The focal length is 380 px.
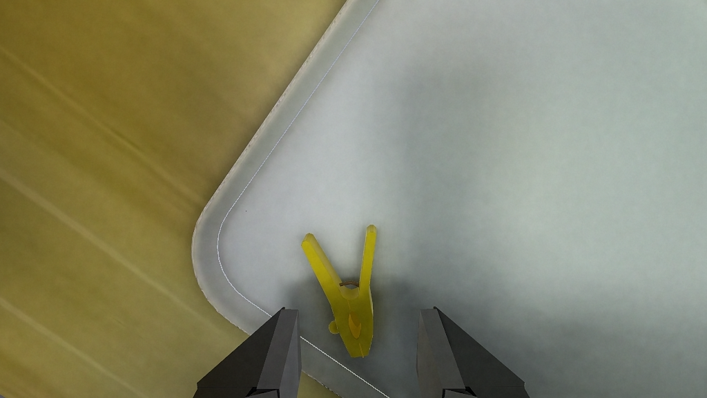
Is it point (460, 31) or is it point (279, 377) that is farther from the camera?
point (460, 31)

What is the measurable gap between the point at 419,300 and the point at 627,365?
0.100 meters

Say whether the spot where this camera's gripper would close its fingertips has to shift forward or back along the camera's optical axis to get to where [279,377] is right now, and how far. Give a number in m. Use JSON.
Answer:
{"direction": "back", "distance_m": 0.036}

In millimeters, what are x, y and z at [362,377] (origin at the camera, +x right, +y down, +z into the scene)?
(4, 84, 179)

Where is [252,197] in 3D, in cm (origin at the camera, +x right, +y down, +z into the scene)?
(-4.3, 0.0, 16.2)

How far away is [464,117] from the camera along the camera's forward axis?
15.0 centimetres

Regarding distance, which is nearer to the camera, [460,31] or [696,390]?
[460,31]

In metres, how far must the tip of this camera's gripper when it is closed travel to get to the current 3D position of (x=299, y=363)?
0.023

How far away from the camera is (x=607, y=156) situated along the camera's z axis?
15.2 centimetres

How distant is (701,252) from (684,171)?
3.7 cm

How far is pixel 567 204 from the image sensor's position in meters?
0.157

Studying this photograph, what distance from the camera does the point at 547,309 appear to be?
16.8cm

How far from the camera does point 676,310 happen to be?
0.544 feet

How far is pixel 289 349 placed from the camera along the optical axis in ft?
0.380

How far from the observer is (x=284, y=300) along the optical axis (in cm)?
17.3

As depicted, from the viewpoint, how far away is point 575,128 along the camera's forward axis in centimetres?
15.0

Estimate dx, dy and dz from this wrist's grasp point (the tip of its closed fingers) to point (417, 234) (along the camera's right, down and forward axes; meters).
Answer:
(0.025, -0.036, 0.023)

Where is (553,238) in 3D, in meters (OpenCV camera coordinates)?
(0.085, 0.017, 0.161)

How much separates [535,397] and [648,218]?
0.315 feet

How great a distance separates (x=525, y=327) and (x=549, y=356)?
0.062ft

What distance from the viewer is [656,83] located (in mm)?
144

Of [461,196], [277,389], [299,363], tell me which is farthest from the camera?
[461,196]

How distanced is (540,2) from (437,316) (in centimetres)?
12.0

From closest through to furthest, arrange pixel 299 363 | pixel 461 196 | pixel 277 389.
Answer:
pixel 277 389 < pixel 299 363 < pixel 461 196

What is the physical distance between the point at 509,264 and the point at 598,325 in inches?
2.00

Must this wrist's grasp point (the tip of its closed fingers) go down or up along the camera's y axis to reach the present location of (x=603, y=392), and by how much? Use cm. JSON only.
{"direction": "down", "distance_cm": 3.9}
